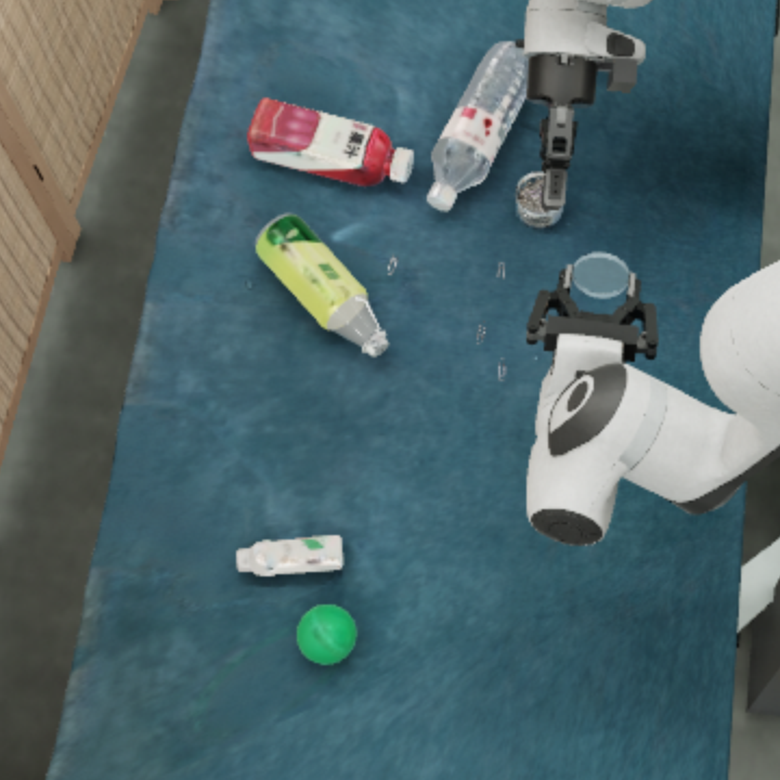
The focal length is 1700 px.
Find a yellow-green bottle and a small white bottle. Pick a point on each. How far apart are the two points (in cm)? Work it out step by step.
Yellow-green bottle: at (300, 252), depth ≈ 193.9 cm
Small white bottle: at (319, 551), depth ≈ 183.5 cm
Offset across the image ≈ 33.0 cm
Depth offset = 193.9 - 183.5 = 10.4 cm
Straight-line distance = √(offset across the image² + depth offset²) = √(33.0² + 10.4²) = 34.6 cm
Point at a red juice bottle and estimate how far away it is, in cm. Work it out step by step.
Position in the image: (304, 146)
Edges: (251, 125), (392, 162)
Apparent size = √((392 - 251)² + (162 - 125)²) = 146 px
Real size ≈ 17.1 cm
Distance = focal length × real size / apparent size = 1700 × 17.1 / 146 = 199.1 cm
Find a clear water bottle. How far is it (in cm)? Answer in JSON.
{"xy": [501, 100], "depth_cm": 203.4}
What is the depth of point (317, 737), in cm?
179.7
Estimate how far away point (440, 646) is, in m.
1.841
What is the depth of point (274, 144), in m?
2.001
